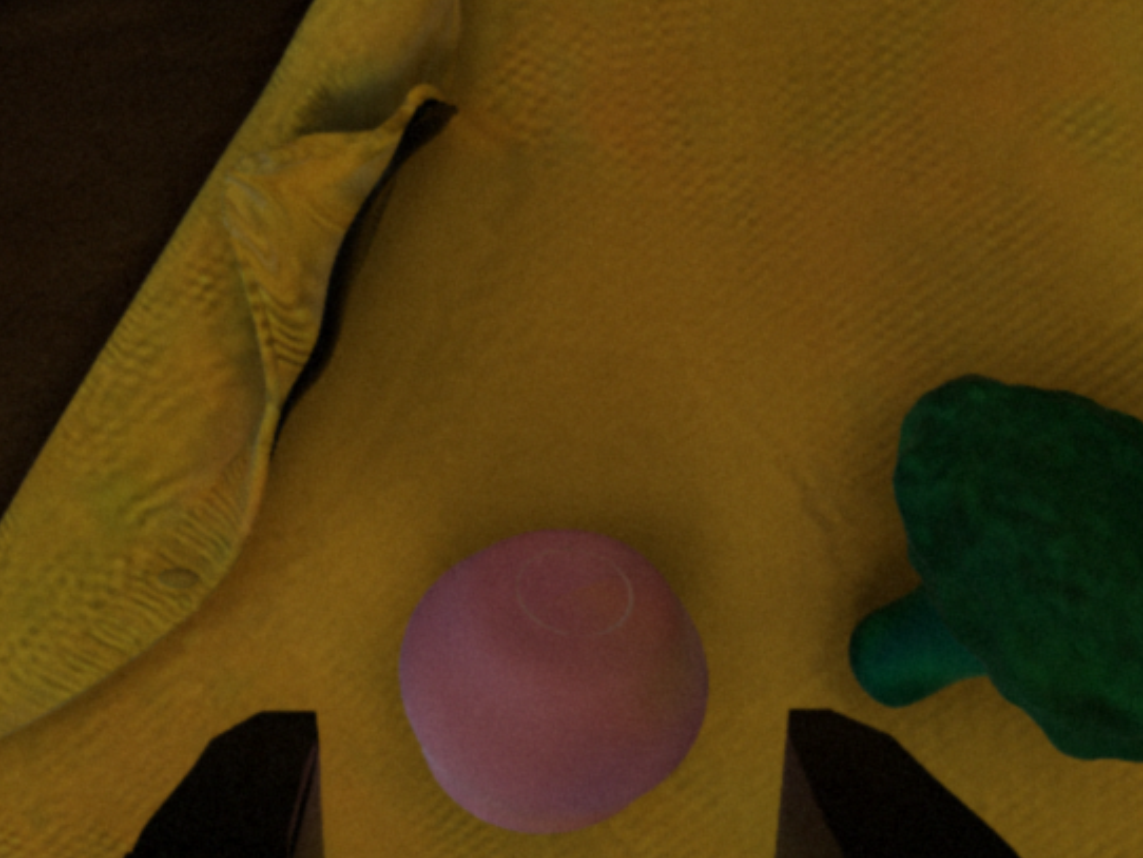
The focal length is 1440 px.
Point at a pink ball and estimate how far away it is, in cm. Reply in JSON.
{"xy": [490, 665], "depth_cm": 18.5}
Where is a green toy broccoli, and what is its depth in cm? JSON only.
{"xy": [1004, 475], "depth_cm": 17.6}
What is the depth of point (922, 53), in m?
0.204
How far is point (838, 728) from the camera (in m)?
0.162
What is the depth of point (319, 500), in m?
0.218
